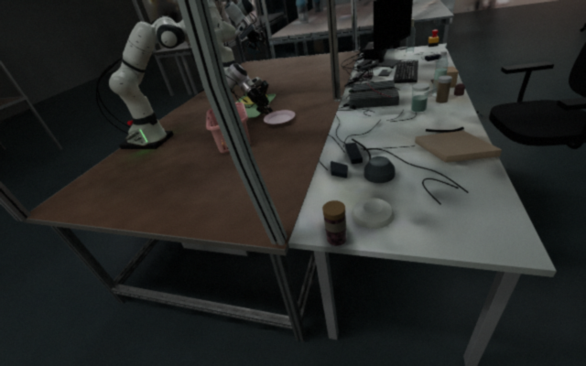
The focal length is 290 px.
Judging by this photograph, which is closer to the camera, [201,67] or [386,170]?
[201,67]

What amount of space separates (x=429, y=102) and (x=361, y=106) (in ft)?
1.185

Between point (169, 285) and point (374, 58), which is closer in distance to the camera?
point (169, 285)

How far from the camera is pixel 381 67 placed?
7.246 ft

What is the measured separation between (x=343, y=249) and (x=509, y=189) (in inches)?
23.20

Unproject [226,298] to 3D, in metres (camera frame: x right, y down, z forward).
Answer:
(-0.368, 0.642, 1.614)

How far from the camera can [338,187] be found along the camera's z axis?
1105 millimetres

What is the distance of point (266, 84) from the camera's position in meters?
1.726

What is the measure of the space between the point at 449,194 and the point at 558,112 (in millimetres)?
1377

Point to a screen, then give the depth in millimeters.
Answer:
(393, 26), 2080 millimeters

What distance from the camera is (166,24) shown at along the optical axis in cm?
134.0

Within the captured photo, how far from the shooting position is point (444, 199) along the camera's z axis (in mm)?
964

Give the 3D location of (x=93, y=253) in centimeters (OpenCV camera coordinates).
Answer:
(-142.7, 50.8, 208.6)

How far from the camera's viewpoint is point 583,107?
4.444ft

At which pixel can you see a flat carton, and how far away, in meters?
(443, 145), 1.168 meters

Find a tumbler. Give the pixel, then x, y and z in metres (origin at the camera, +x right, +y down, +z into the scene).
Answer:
(422,100), at (0.648, -0.415, 1.457)

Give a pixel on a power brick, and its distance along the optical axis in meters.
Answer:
(352, 154), 1.232 meters

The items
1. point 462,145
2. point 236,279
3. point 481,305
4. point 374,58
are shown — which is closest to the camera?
point 462,145

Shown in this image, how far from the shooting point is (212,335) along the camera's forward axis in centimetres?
145.6

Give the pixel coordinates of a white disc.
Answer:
(374, 214)

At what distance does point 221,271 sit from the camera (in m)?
1.776

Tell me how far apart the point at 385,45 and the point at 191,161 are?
1596mm
